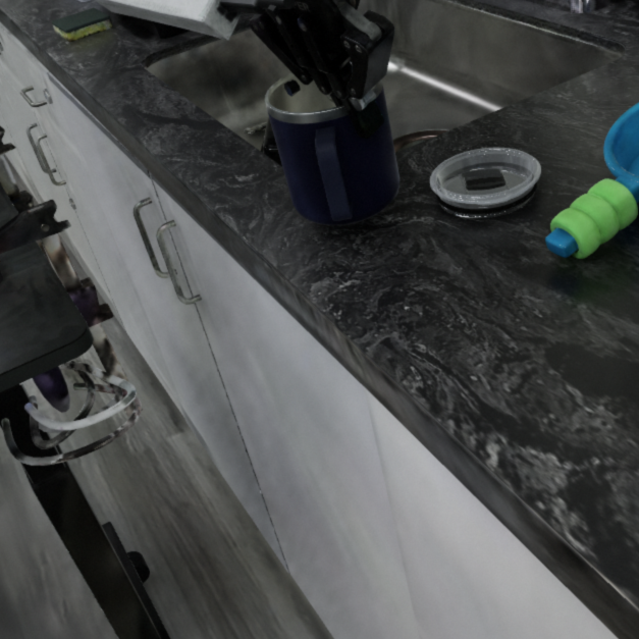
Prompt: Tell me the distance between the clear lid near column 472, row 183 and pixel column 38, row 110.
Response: 1206 mm or so.

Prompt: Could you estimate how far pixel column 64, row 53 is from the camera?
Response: About 1289 mm from the camera.

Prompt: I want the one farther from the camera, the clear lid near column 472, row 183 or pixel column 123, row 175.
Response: Pixel column 123, row 175 is deeper.

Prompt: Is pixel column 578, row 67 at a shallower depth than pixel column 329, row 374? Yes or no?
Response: No.

